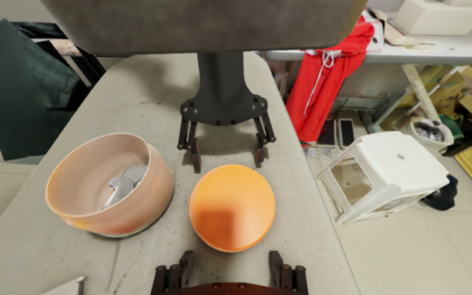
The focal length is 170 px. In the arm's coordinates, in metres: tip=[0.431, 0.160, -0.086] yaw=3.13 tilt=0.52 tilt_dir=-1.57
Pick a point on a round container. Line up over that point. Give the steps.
Round container: pixel (82, 201)
Where the gripper would land: (231, 261)
Gap right in the image ≈ -0.149 m
Gap up in the image ≈ 0.049 m
Image right, in the arm's axes = (cos(yaw), sin(yaw)) = (cos(3.13), sin(3.13)) = (-1.000, 0.012)
Image up, in the arm's axes = (-sin(yaw), cos(yaw)) = (-0.012, -1.000)
Move = gap right * image right + gap up * image up = -0.149 * (-1.000, 0.012) + 0.049 * (-0.012, -1.000) = (0.148, -0.051) m
New position = tip + move = (0.431, 0.160) + (0.148, -0.051) = (0.579, 0.109) m
Length of the move = sqrt(0.148^2 + (-0.051)^2) = 0.157 m
Lined up before moving (within 0.02 m)? 0.157 >= 0.02, so no
